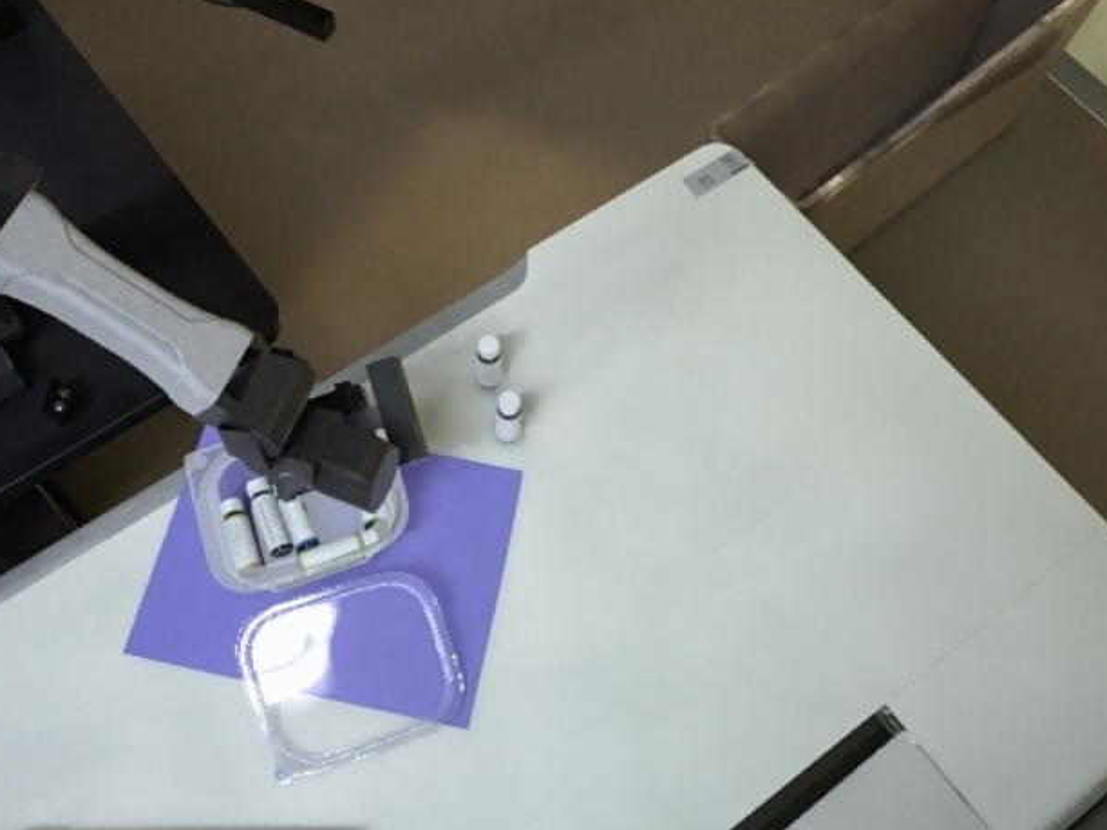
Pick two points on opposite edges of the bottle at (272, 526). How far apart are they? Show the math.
Physical span: about 8.1 cm
Edge pixels: (254, 479), (284, 556)
Span in the image = sqrt((284 - 254)^2 + (556 - 479)^2) = 83 px
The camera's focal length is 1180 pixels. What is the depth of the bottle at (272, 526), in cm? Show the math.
Depth = focal length * physical span / span in the image = 1180 * 8.1 / 83 = 115.2 cm
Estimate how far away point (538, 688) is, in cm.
109.2
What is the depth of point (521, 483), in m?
1.181
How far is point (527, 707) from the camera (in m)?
1.084
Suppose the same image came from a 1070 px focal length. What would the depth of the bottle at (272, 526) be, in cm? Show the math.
Depth = focal length * physical span / span in the image = 1070 * 8.1 / 83 = 104.4 cm
